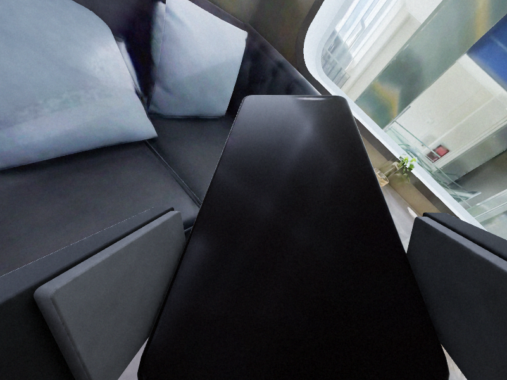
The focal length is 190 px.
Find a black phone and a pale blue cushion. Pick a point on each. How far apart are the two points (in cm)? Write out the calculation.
Black phone: at (285, 208), depth: about 7.4 cm
Pale blue cushion: at (190, 74), depth: about 72.3 cm
Gap across the image: about 59.6 cm
Depth gap = 72.3 - 7.4 = 64.9 cm
Total distance = sqrt(gap across the image^2 + depth gap^2) = sqrt(59.6^2 + 64.9^2) = 88.1 cm
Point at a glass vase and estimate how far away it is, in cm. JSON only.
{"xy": [394, 162], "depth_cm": 99.4}
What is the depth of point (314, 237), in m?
0.066
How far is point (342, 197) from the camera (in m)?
0.078
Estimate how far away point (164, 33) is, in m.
0.636
